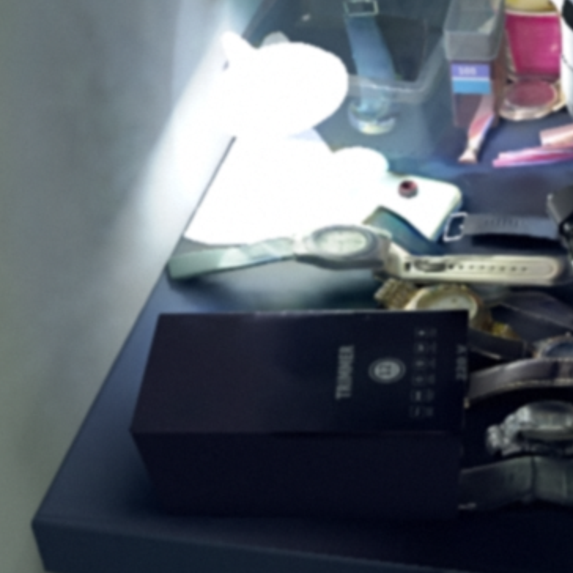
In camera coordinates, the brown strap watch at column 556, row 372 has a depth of 44 inches.
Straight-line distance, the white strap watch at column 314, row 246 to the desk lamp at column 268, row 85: 5 inches.
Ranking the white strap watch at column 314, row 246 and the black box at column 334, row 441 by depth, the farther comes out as the white strap watch.
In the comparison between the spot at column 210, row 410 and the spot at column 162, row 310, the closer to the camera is the spot at column 210, row 410.
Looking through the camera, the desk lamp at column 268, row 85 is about 48 inches away.
